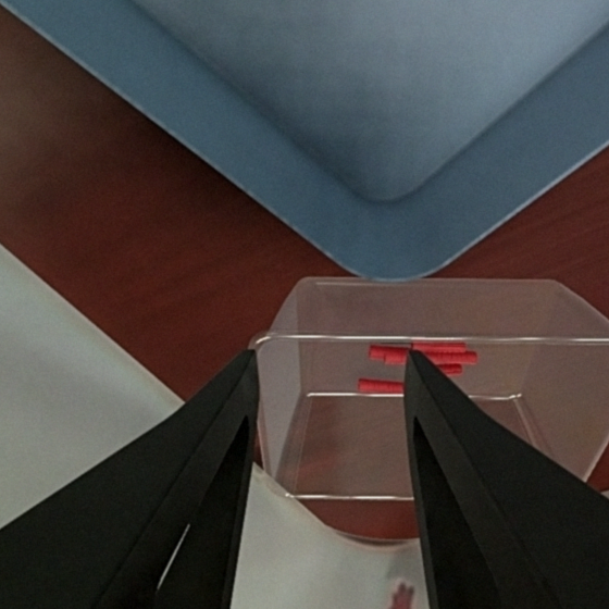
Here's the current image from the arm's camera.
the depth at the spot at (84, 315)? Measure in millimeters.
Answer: 240
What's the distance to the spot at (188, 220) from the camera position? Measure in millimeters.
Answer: 202
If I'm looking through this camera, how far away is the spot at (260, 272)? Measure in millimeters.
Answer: 217
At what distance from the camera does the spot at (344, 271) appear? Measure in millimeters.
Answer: 214
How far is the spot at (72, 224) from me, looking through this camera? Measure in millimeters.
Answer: 206
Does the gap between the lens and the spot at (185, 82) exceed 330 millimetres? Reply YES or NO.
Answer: NO.
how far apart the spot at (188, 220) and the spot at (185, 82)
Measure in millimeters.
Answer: 64
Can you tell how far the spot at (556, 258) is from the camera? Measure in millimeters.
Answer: 203
